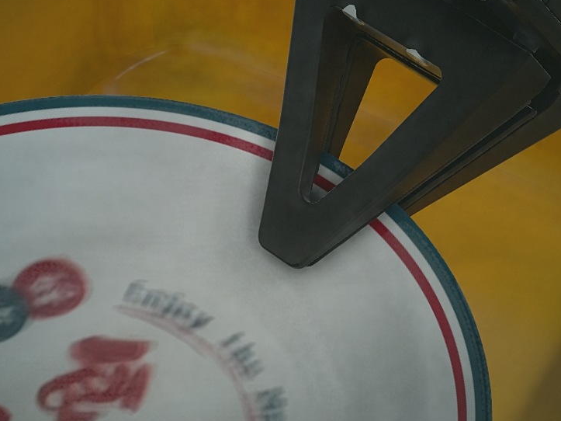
Estimate the distance from the camera to pixel 31,236. Answer in a sentence. Answer: It's 58.5 cm away.
what is distance of pixel 199,330 to the camera
Tell me briefly. Answer: About 56.5 cm.
Find the depth of pixel 499,229. Answer in a sentence. Answer: Its depth is about 71.1 cm.
Pixel 423,116 is less than 30 cm from camera, true? Answer: no
Where along the depth axis is pixel 32,331, counting from the camera? Tell me briefly. Answer: About 56.7 cm from the camera.
